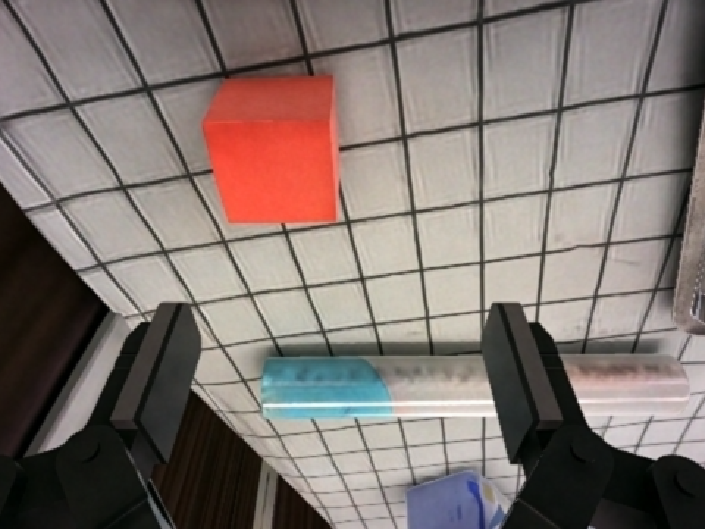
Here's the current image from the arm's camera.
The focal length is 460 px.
With 11 cm more along my pointing direction, would I still be short of the red-orange block? Answer yes or no.
no
Quick one: is the red-orange block leftward of the tool tip? Answer yes or no.
yes
How long is a straight line from the fingertips to the surface at column 265, row 72 (centimetres)? No need to be exact.
13 cm
The surface at column 517, row 132 right of the gripper? Answer yes or no.
yes
Measured only along the gripper's pointing direction, how far away from the fingertips is the surface at column 517, row 132 (centimetres)? No need to be exact.
12 cm
